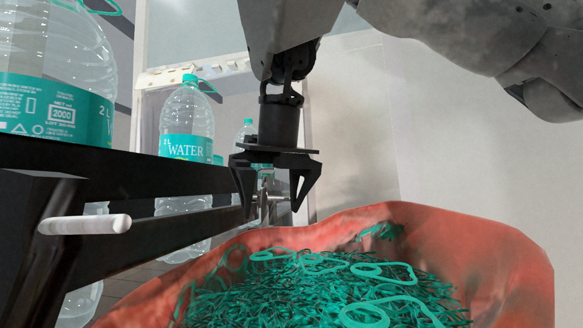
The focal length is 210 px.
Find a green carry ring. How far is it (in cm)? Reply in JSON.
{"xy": [266, 257], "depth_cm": 28.8}
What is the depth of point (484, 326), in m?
0.123
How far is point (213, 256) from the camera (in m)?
0.340
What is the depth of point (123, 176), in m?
0.205
